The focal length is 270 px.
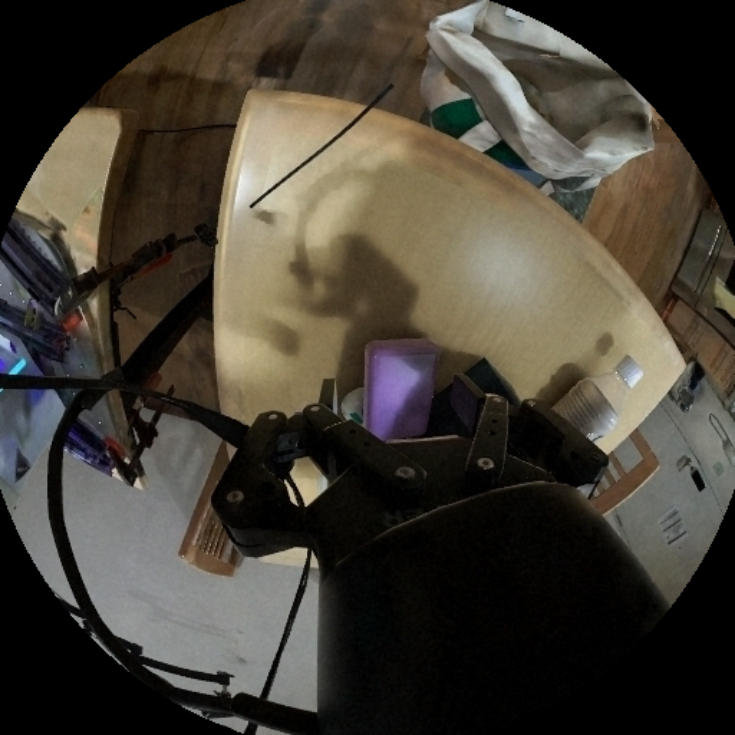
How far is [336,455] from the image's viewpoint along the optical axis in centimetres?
9.5

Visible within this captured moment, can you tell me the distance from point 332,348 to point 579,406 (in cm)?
24.2

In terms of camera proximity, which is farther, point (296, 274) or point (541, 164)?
point (541, 164)

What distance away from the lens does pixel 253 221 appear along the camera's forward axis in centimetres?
12.6

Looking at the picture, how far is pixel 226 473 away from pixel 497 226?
0.185 metres

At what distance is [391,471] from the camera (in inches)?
2.82

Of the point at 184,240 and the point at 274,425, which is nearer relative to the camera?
the point at 274,425

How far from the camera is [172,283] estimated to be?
2.783 ft

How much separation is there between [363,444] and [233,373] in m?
0.156

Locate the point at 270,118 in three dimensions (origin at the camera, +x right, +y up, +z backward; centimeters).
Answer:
(-5.0, 12.9, -8.8)

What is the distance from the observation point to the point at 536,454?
0.362 feet

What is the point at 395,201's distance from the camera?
0.413 feet

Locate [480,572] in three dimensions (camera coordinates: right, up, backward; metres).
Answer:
(0.015, -0.027, -0.026)

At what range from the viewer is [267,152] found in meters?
0.101

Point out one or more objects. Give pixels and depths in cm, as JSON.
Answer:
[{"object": "chair", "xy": [632, 484], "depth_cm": 42.9}, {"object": "white cloth bag", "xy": [490, 108], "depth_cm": 14.8}, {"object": "purple rounded block", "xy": [398, 411], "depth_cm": 18.6}]

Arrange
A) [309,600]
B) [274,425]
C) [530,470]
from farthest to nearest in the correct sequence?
[309,600] → [274,425] → [530,470]

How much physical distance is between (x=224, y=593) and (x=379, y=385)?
121.9 centimetres

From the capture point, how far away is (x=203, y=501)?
0.584 metres
